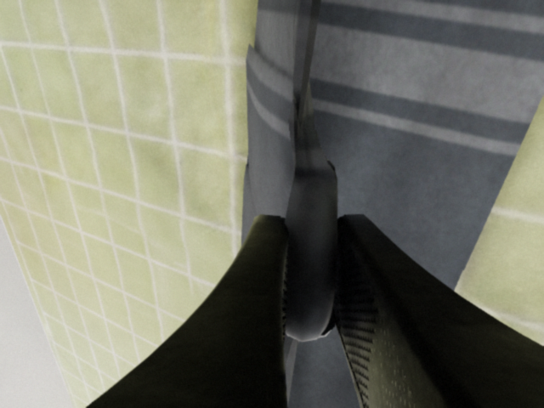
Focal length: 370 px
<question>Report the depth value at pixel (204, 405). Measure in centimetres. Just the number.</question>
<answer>3.4</answer>
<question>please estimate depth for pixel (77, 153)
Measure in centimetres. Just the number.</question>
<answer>27.0</answer>
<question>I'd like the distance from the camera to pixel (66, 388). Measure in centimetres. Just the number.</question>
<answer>50.0</answer>
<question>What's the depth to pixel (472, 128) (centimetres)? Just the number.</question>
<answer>12.9</answer>
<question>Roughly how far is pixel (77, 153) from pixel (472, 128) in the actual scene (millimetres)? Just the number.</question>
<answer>252</answer>
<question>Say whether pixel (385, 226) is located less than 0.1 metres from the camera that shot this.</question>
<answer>nope</answer>
